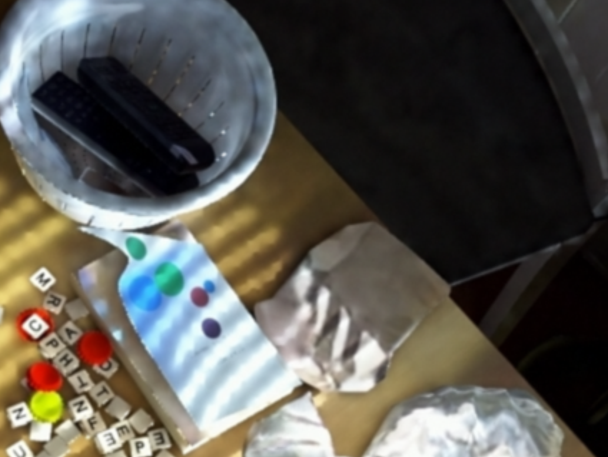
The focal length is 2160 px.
The brown paper bag at (354, 281) and the chair at (341, 56) sit about 49cm from each other.
The estimated distance from the spot at pixel (545, 371) to the spot at pixel (505, 400) is 93cm.
The spot at pixel (395, 27) appears at a camera distance of 257cm.
The estimated depth of the paperback book at (193, 383) from the camera is 198cm.
Of the brown paper bag at (354, 281) and the chair at (341, 56), nearest the camera position is the brown paper bag.
The estimated depth of the spot at pixel (112, 155) from the camera is 203cm.
